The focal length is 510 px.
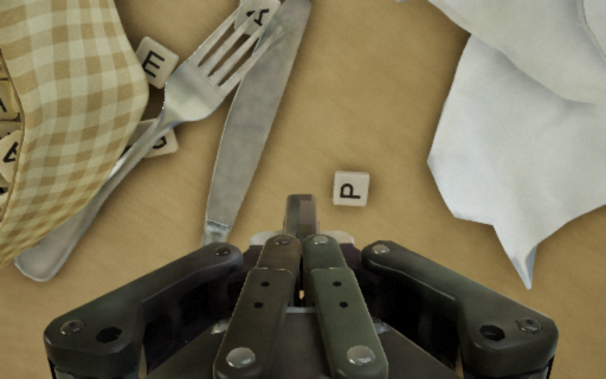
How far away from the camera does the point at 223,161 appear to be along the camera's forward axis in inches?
10.64

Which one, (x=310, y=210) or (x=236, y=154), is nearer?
(x=310, y=210)

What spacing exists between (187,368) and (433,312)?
0.07 metres

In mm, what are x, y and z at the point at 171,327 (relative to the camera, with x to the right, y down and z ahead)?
(-37, 38, 143)

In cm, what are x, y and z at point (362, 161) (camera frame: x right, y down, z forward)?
(3.2, -1.5, 27.7)

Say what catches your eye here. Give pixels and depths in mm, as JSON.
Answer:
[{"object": "fork", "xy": [199, 97], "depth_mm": 260}, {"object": "tile", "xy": [355, 185], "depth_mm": 277}]

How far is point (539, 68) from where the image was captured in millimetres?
231

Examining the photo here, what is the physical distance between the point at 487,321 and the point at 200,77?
0.607 feet

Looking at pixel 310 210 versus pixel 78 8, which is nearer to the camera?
pixel 310 210

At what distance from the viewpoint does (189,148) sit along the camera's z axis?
0.27 metres

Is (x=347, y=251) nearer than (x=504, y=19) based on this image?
Yes

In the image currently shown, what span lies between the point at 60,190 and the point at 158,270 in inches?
4.75

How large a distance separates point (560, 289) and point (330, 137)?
17.1 cm

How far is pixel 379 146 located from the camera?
0.27m

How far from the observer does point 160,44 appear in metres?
0.25

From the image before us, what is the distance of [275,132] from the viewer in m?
0.27

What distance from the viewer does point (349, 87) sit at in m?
0.26

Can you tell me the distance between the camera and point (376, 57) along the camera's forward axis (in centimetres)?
25.5
